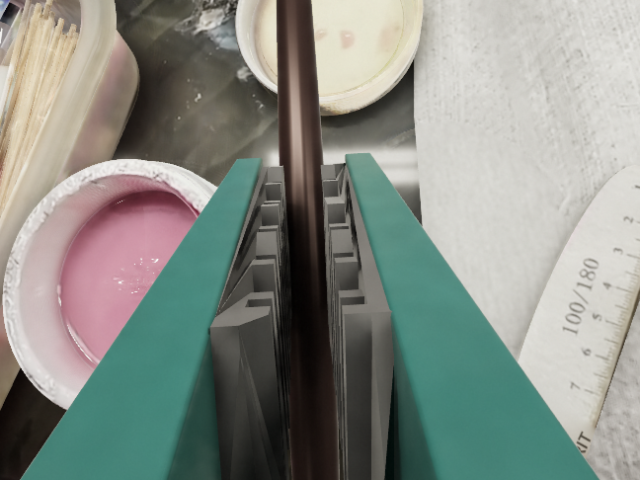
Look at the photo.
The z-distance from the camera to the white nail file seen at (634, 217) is 5 in.
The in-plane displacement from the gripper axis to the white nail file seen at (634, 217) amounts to 4 in right and 1 in down.
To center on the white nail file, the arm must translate right.
